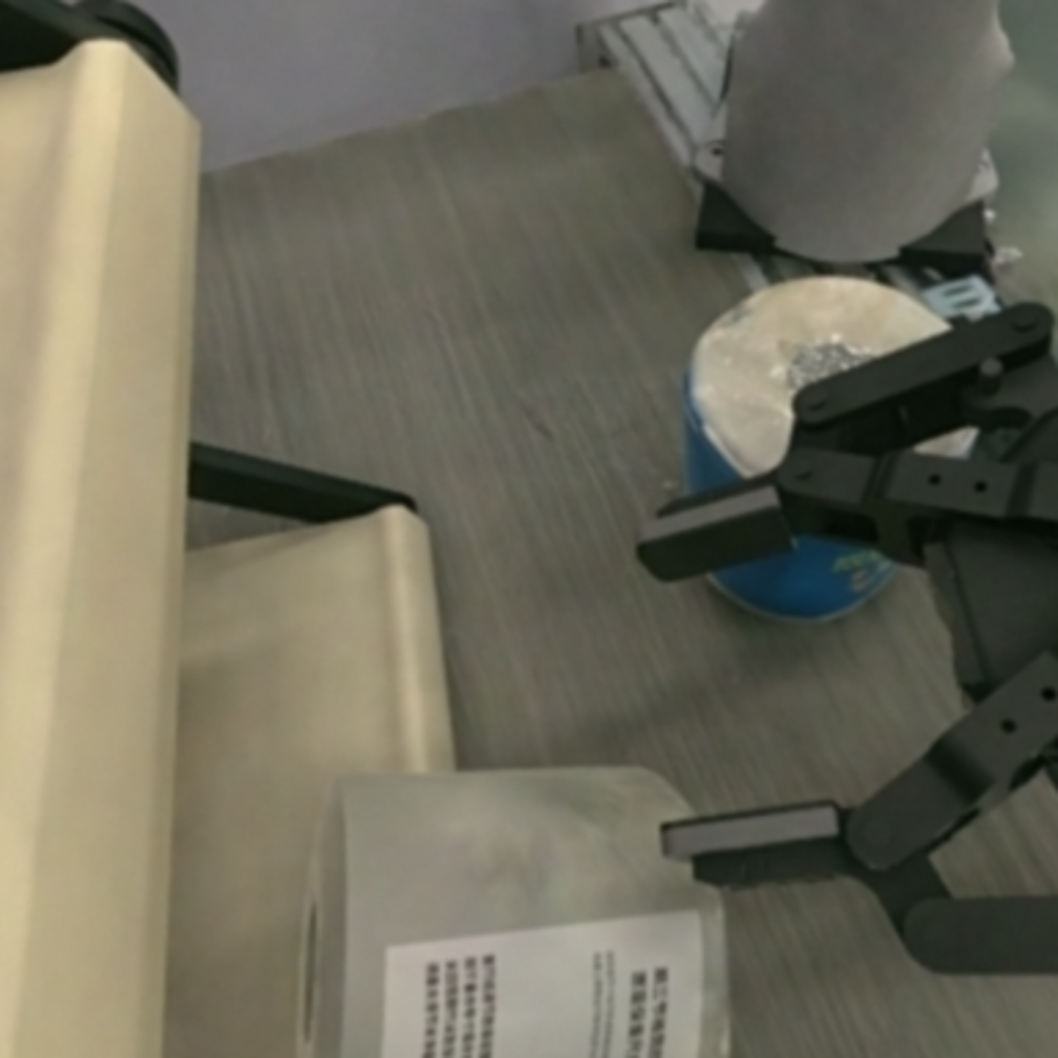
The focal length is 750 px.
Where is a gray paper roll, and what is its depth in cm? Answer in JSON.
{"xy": [430, 894], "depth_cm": 19.1}
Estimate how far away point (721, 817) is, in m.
0.15
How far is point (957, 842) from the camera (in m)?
0.32
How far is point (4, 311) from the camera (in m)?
0.14
